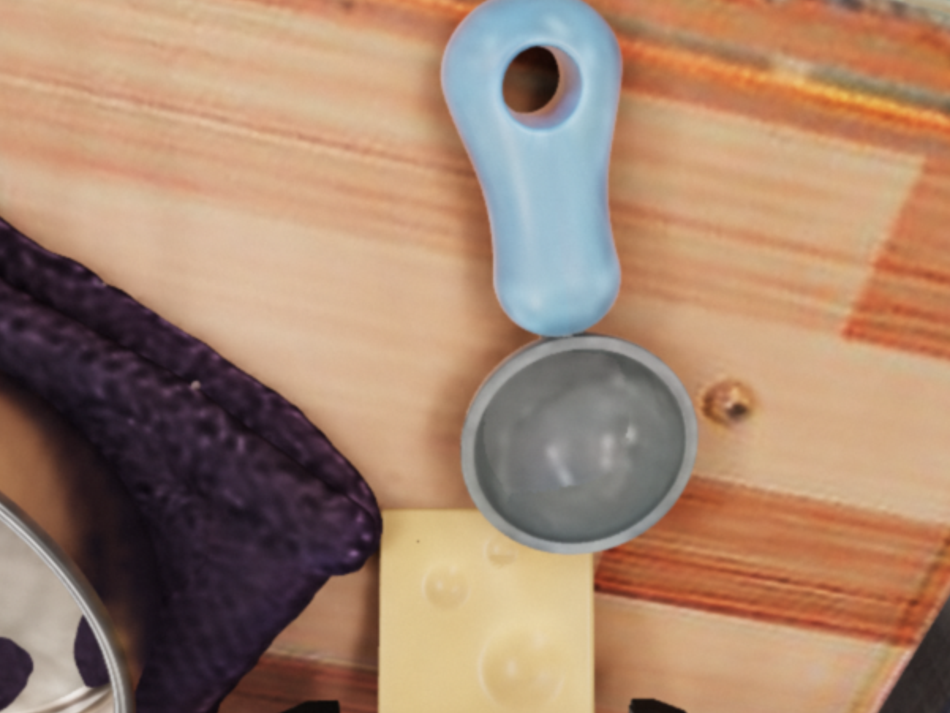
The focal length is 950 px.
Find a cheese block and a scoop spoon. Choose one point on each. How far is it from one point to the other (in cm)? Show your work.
Cheese block: at (493, 607), depth ≈ 16.8 cm
Scoop spoon: at (585, 410), depth ≈ 15.8 cm
Offset in the image plane ≈ 3.8 cm
Depth offset = 16.8 - 15.8 = 1.0 cm
Straight-line distance = sqrt(offset in the image plane^2 + depth offset^2) = sqrt(3.8^2 + 1.0^2) = 3.9 cm
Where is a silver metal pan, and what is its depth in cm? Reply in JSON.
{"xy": [79, 528], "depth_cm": 13.7}
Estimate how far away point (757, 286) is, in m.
0.150
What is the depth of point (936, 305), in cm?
15.2
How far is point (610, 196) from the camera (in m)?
0.143
